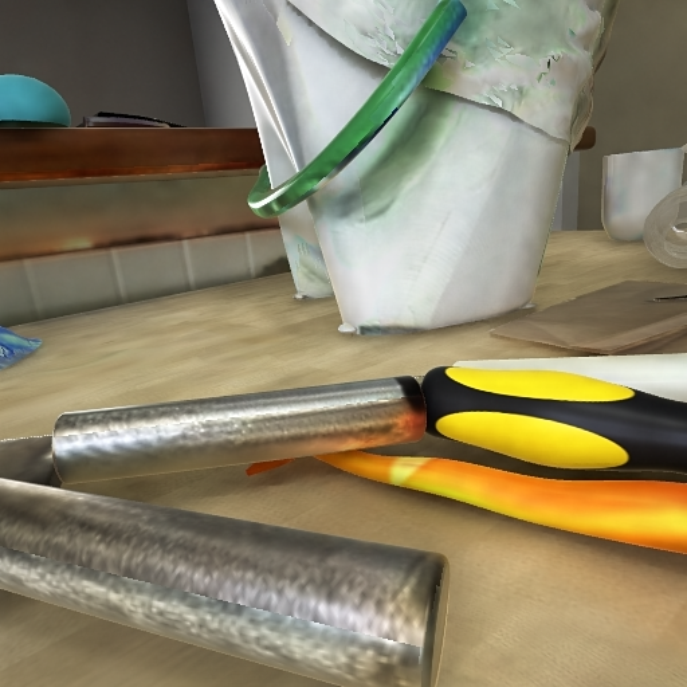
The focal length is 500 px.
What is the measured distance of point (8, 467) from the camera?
13.2cm

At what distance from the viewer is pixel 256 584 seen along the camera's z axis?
0.069 meters

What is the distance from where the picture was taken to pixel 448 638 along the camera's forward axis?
0.096 meters

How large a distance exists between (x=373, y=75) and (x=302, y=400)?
0.618 feet

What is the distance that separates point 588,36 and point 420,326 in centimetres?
16.8

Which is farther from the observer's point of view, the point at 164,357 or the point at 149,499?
the point at 164,357

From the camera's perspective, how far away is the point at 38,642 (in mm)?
105

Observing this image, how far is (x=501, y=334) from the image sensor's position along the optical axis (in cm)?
27.4

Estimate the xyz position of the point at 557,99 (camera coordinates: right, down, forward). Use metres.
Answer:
(0.108, -0.123, 0.254)

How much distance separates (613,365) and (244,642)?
156 millimetres

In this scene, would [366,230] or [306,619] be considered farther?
[366,230]

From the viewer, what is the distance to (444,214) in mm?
276

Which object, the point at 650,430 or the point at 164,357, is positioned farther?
the point at 164,357

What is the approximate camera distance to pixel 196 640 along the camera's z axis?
7.3 centimetres

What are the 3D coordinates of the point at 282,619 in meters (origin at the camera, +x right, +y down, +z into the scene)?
(-0.008, 0.037, 0.067)

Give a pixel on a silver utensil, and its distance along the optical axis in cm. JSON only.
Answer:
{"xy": [145, 561], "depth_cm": 7.5}

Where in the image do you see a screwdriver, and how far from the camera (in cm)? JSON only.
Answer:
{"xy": [502, 409], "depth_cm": 14.2}

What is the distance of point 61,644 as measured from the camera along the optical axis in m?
0.104
